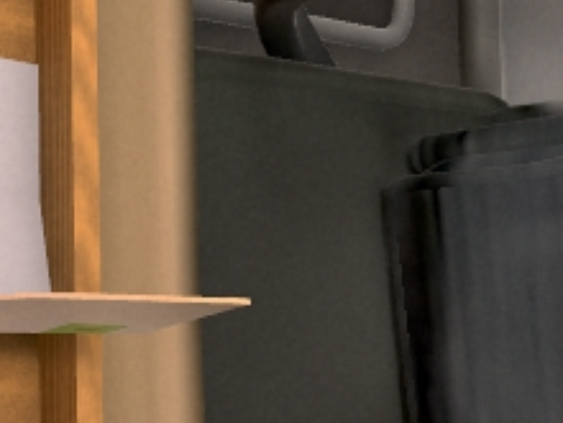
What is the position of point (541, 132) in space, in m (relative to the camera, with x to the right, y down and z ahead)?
(0.193, -0.059, 0.907)

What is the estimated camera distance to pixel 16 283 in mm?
310

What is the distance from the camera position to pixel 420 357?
0.924 meters

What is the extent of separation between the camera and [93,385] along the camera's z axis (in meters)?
0.312

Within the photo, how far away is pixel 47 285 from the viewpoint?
0.317 meters

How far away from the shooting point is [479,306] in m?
0.901

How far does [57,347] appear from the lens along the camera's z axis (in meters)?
0.315

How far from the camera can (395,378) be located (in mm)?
944

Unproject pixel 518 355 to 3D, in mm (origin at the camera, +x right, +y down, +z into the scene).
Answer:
(174, 105, 889)

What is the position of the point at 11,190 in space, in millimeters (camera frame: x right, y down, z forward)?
(-70, -5, 316)

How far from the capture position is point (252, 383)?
0.838 metres

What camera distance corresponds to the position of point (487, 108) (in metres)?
1.053
